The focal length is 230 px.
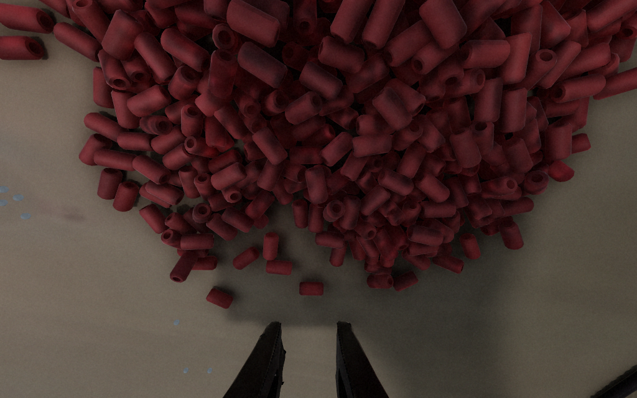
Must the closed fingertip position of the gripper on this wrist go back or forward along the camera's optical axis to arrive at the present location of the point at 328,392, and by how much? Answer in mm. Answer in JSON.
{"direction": "forward", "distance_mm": 48}

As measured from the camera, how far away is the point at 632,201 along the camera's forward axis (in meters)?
0.09

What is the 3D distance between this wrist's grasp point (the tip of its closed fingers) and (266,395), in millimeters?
29

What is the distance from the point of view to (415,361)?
12.9cm

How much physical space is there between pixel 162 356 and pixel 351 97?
15.5cm

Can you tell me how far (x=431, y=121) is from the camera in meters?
0.07

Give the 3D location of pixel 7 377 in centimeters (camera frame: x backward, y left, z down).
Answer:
(-12.8, 17.0, 9.8)

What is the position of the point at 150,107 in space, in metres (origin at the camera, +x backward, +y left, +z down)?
(-0.066, 0.048, -0.026)

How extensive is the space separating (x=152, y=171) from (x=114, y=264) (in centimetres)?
5.7

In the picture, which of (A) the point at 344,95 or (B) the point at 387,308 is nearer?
(A) the point at 344,95

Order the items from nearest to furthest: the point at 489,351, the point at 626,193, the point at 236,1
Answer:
the point at 236,1 < the point at 626,193 < the point at 489,351

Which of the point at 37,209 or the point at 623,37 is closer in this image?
the point at 623,37

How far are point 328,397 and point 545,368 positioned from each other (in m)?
0.13

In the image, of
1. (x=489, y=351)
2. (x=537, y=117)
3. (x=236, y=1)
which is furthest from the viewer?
(x=489, y=351)

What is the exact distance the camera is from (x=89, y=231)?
0.09m

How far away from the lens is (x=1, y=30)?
0.217 ft

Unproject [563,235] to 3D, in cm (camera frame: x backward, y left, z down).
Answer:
(-9.7, -10.2, 1.5)

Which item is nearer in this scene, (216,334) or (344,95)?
(344,95)

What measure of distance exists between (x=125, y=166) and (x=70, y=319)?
0.313 feet

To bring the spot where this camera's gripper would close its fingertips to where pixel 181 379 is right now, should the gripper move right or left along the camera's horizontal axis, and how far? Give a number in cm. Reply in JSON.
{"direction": "left", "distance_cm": 7.3}

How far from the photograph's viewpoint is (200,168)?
7.7cm

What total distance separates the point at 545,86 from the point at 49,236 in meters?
0.18

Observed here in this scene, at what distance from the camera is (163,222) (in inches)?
3.34

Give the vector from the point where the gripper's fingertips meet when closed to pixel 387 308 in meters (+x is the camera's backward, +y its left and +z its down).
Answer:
(-0.022, -0.036, 0.000)

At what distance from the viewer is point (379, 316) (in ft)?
0.38

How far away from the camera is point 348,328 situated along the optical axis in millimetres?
84

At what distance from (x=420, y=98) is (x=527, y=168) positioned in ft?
0.14
